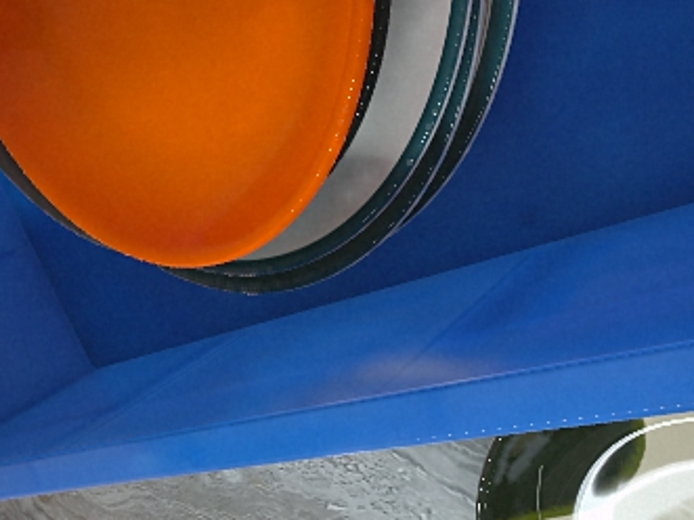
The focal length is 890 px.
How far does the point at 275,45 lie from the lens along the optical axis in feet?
0.70

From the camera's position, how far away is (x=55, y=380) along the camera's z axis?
0.38 meters

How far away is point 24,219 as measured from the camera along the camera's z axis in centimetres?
38.0

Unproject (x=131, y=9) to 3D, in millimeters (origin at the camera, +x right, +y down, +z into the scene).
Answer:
(-55, -64, 239)

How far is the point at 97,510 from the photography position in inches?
17.21

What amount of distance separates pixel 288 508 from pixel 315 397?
6.95 inches

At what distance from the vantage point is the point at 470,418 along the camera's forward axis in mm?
163

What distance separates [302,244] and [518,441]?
87 millimetres

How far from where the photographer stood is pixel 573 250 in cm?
22.7

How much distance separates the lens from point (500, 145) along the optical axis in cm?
24.7

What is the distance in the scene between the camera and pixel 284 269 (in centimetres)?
24.8

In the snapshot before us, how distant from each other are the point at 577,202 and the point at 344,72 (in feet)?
0.28

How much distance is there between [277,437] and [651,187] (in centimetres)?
11.4

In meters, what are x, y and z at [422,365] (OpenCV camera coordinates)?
(0.016, 0.022, 0.184)

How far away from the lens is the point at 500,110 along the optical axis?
9.57 inches

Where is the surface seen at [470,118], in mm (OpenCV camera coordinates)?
(30, -33, 214)
